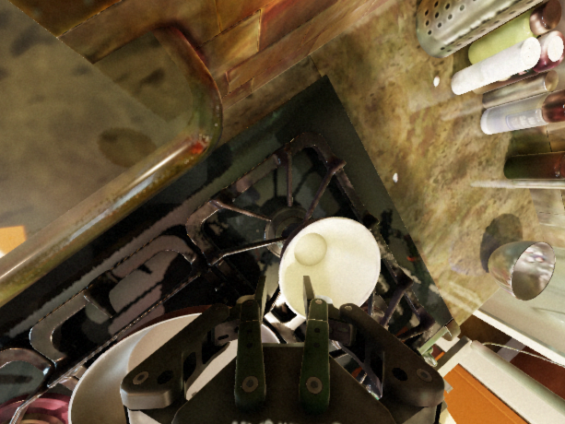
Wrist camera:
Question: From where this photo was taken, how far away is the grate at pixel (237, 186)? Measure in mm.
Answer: Around 256 millimeters.

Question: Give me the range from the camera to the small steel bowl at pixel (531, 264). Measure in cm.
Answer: About 41.5 centimeters from the camera.

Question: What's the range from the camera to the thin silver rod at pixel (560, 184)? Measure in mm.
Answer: Depth: 343 millimeters.

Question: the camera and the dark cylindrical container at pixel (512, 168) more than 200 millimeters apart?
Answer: Yes.

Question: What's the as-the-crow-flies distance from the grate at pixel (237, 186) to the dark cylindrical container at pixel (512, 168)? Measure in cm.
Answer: Looks like 53.0 centimeters.

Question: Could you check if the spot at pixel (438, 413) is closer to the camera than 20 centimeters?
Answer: Yes.

